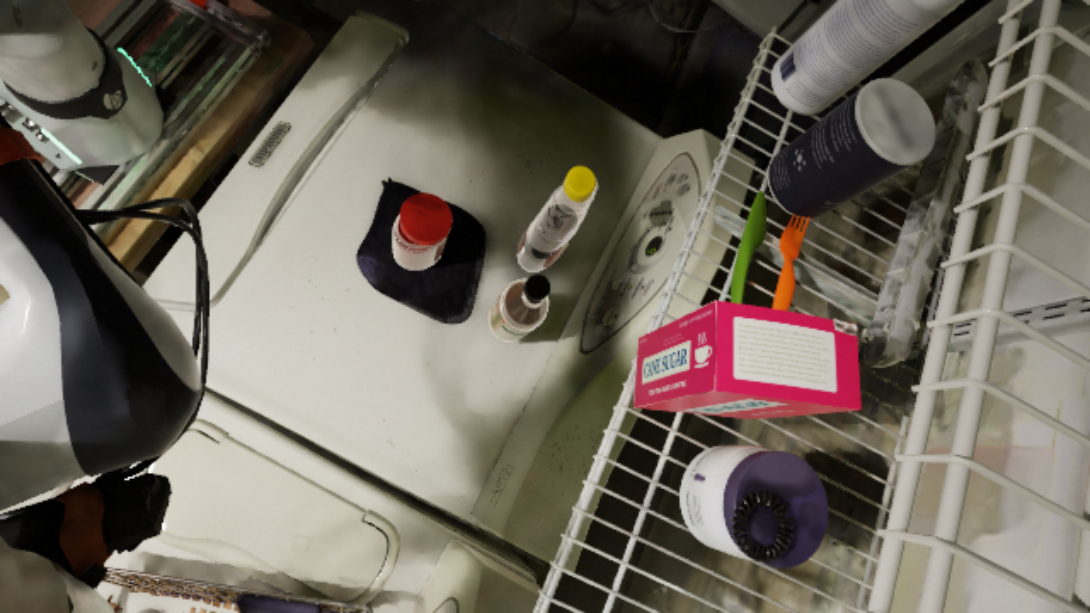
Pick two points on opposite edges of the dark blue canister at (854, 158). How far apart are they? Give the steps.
Physical span ≈ 8.2 cm
Endpoints: (826, 114), (874, 187)
Span in pixels = √((874 - 826)² + (187 - 114)²) = 87 px
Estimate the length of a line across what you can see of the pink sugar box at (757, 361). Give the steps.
Physical span ≈ 18.1 cm
Endpoints: (637, 350), (858, 372)
Span in pixels = √((858 - 637)² + (372 - 350)²) = 222 px
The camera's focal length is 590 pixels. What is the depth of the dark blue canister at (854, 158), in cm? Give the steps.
Distance from the camera = focal length · physical span / span in pixels = 590 · 8.2 / 87 = 55.6 cm
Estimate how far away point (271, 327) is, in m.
0.787
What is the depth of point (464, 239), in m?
0.864
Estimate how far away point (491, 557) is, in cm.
78.4
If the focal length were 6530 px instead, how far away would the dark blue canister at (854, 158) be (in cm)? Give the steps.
Distance from the camera = focal length · physical span / span in pixels = 6530 · 8.2 / 87 = 615.5 cm
